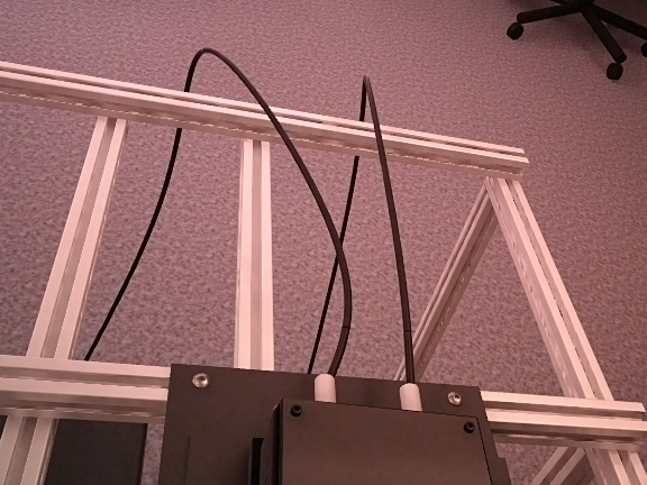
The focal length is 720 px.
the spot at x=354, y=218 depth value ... 1.53 m
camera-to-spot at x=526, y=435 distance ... 0.39 m
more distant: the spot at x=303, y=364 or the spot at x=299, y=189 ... the spot at x=299, y=189
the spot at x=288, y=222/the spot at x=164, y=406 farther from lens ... the spot at x=288, y=222
